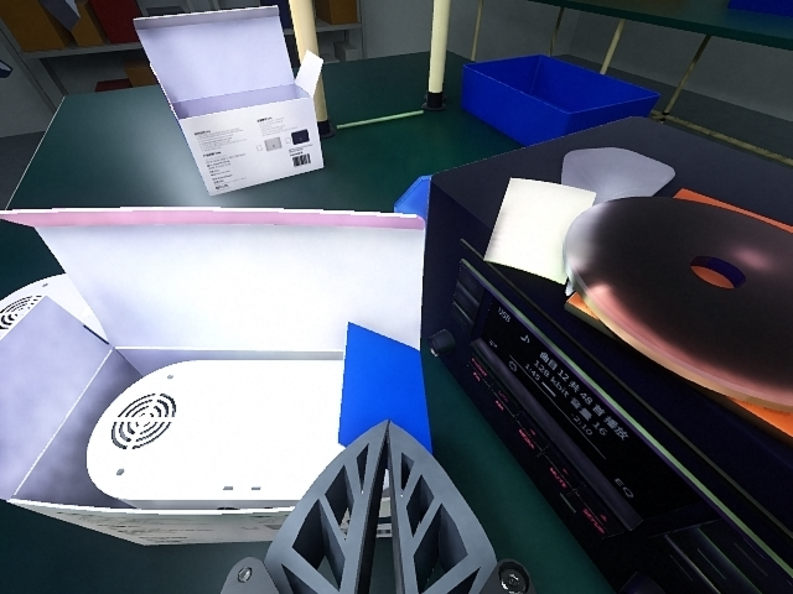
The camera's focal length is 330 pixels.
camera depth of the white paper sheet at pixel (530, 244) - 153 millimeters
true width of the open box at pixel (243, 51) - 206 millimeters
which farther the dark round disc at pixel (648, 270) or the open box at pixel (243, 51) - The open box
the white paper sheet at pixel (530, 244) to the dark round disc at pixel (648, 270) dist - 45 millimeters
